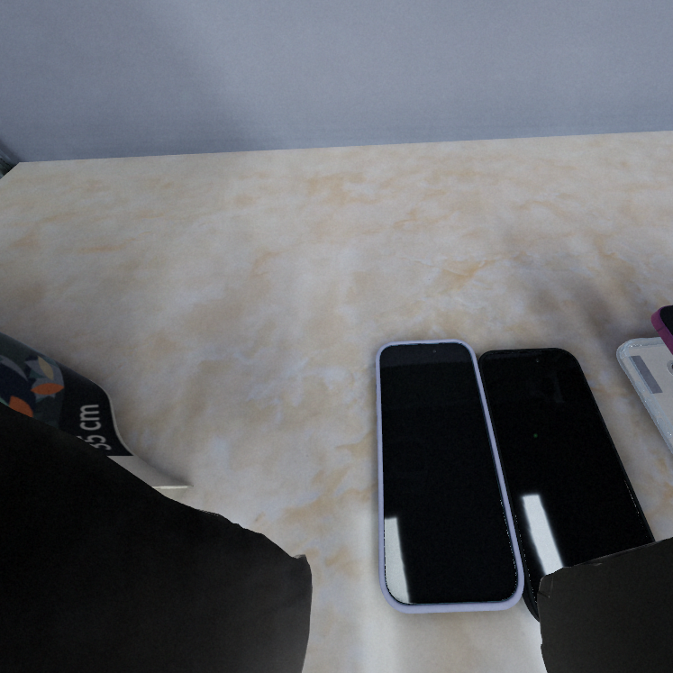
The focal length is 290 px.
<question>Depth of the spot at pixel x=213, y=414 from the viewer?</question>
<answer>23.9 centimeters</answer>
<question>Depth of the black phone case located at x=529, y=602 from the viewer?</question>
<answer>14.7 centimeters</answer>
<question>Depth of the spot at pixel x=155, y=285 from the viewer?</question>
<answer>31.3 centimeters</answer>
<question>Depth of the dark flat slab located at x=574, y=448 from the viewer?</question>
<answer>16.8 centimeters</answer>
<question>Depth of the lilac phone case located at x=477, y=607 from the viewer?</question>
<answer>14.9 centimeters</answer>
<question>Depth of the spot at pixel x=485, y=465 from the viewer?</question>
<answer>17.5 centimeters</answer>
